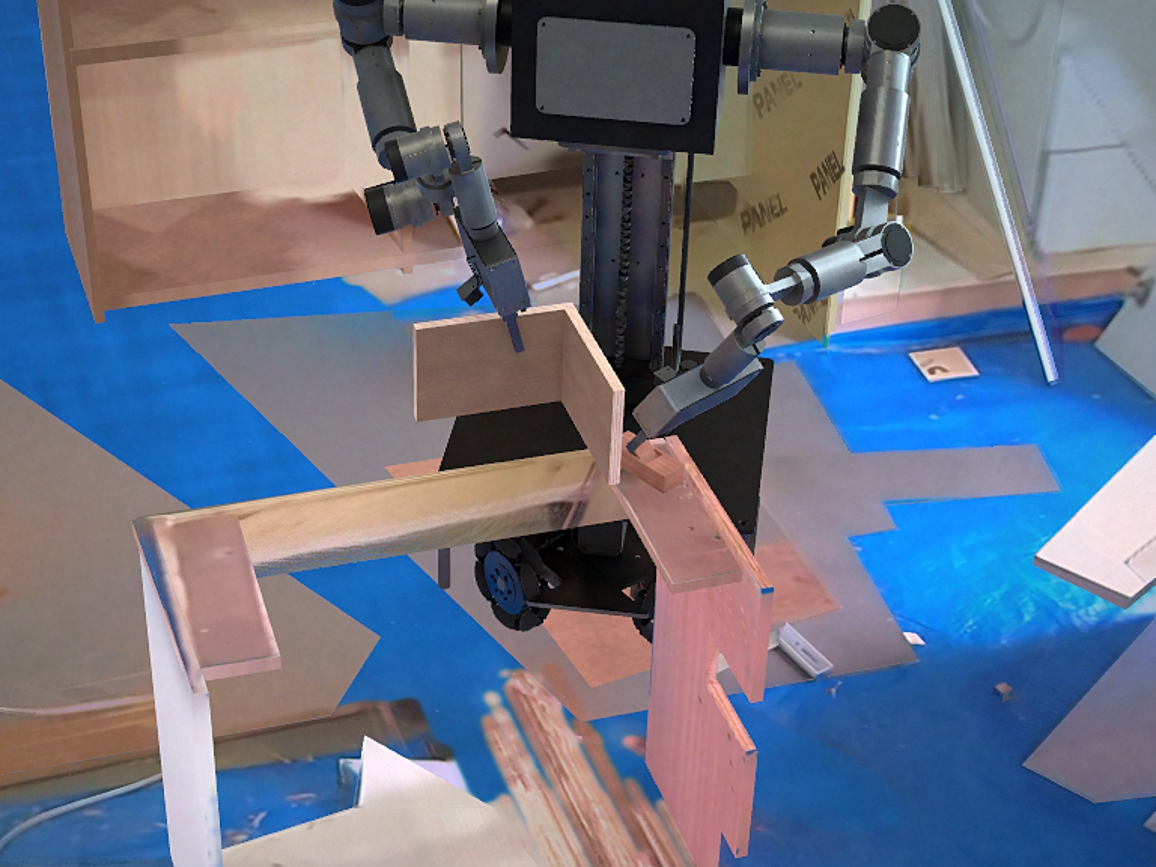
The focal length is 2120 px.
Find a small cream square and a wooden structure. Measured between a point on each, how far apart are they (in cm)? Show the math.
Small cream square: at (938, 365), depth ~ 422.9 cm
Wooden structure: at (226, 617), depth ~ 257.4 cm
Difference across the image ~ 120.4 cm
Depth difference = 422.9 - 257.4 = 165.5 cm
Straight-line distance = sqrt(difference across the image**2 + depth difference**2) = sqrt(120.4**2 + 165.5**2) = 204.7 cm
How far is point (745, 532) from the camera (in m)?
3.197
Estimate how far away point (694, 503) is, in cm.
279.7
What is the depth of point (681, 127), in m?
2.927
